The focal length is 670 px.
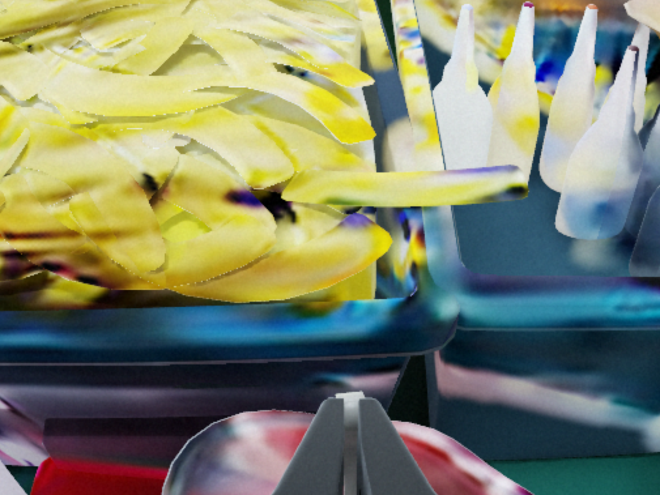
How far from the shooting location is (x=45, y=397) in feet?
0.562

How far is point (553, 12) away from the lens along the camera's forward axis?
323 millimetres

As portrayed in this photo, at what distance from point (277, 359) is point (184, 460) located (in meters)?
0.030

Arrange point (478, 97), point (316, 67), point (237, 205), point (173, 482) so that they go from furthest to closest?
1. point (478, 97)
2. point (316, 67)
3. point (237, 205)
4. point (173, 482)

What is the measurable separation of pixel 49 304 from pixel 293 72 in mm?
97

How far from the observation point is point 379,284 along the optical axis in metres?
0.199

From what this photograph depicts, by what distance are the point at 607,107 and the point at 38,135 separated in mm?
216

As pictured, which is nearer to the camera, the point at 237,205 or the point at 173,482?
the point at 173,482

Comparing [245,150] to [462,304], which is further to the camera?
[245,150]

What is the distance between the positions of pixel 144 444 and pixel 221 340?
0.194ft

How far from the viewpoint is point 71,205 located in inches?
6.18

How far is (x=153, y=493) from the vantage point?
0.598 ft

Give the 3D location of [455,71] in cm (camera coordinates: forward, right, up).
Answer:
(27.9, 5.4, 7.6)

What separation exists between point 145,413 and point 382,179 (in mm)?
92

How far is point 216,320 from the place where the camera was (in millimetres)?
143

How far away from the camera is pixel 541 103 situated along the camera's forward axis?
0.358m

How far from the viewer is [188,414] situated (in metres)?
0.181

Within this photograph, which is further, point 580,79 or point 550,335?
point 580,79

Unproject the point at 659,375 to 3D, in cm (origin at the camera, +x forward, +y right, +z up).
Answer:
(17.7, 9.6, -3.7)

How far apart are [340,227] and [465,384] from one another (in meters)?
0.059

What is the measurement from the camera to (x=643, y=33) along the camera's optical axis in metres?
0.267

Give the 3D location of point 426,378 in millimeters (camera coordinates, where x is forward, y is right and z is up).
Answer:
(240, 35, -48)

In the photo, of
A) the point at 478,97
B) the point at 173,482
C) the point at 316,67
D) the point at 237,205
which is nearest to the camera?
the point at 173,482
